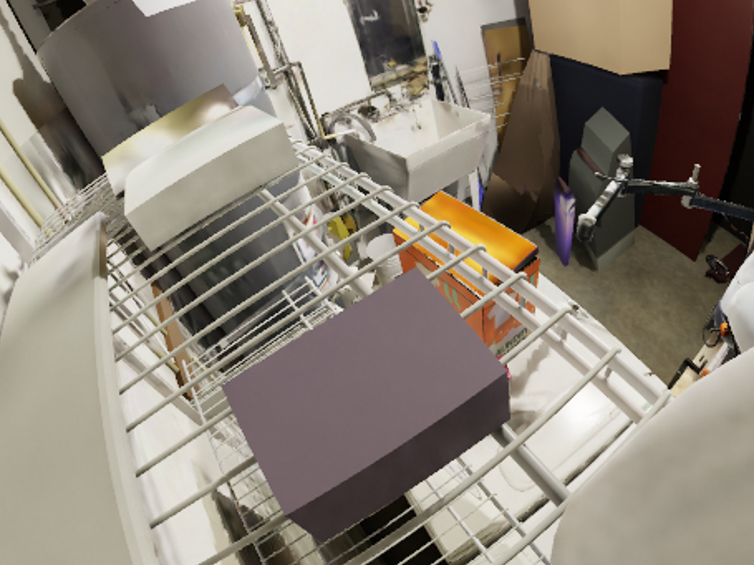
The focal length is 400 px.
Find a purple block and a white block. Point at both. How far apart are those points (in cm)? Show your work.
Purple block: at (333, 423), depth ~ 10.5 cm
White block: at (241, 156), depth ~ 23.9 cm
Difference in the image plane ~ 15.9 cm
Depth difference = 23.9 - 10.5 = 13.4 cm
Distance = sqrt(difference in the image plane**2 + depth difference**2) = sqrt(15.9**2 + 13.4**2) = 20.8 cm
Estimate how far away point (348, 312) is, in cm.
12.0
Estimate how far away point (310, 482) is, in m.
0.10
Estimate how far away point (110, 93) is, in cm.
58.8
